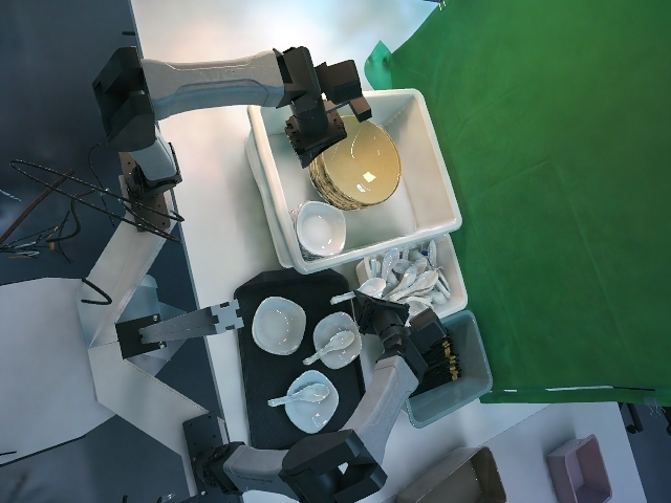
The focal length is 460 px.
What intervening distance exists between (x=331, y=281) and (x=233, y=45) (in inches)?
25.55

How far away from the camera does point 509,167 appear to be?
1124 millimetres

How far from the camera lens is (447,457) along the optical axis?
1.231m

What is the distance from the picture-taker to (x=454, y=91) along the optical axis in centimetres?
122.6

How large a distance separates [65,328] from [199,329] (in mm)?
510

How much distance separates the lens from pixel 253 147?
1.078m

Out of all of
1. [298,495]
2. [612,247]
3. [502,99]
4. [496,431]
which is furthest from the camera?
[496,431]

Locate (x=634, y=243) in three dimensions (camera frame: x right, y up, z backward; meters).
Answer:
(0.596, 0.016, -0.911)

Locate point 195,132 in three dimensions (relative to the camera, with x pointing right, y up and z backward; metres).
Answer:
(-0.326, 0.277, -1.066)

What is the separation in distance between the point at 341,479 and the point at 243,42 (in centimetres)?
103.9

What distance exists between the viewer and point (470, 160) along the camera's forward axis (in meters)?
1.218

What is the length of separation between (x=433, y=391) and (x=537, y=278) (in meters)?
0.420

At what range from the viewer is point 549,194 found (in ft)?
3.429

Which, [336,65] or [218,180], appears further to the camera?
[218,180]

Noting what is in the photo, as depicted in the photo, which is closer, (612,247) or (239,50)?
(612,247)

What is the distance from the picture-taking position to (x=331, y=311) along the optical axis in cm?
115.3

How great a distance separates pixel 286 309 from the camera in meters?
1.077
